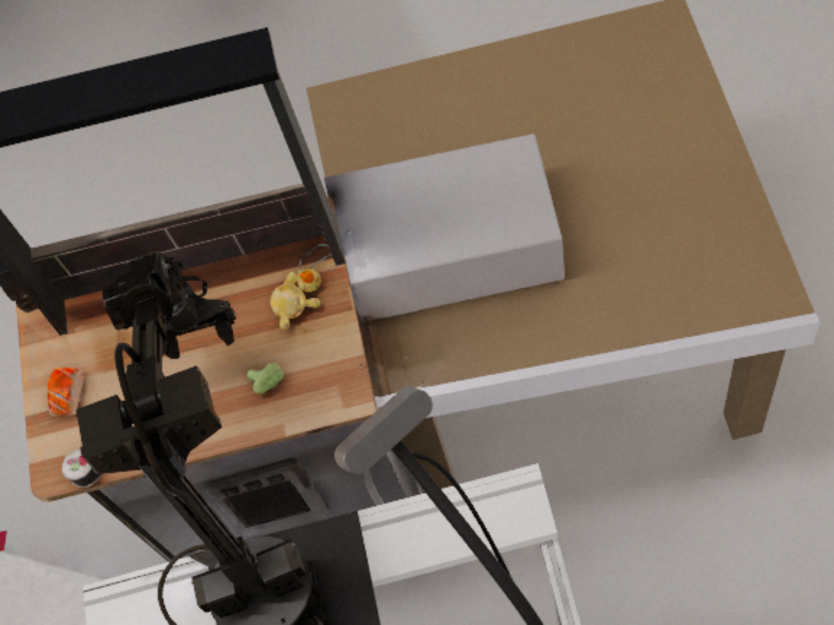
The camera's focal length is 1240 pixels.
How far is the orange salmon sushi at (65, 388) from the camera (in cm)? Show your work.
Real span ≈ 5.6 cm
Edges: (65, 367), (65, 416)
Span in pixels = 416 − 367 = 49 px
Distance from the camera = focal length × real span ÷ span in pixels = 1240 × 5.6 ÷ 49 = 141.7 cm
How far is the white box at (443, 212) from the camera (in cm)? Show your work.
Real span ≈ 18.9 cm
Edges: (431, 154), (462, 300)
Span in pixels = √((462 − 431)² + (300 − 154)²) = 149 px
Distance from the camera = focal length × real span ÷ span in pixels = 1240 × 18.9 ÷ 149 = 157.3 cm
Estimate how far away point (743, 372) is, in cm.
180.8
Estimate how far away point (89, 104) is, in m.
1.180
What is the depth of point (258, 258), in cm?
150.4
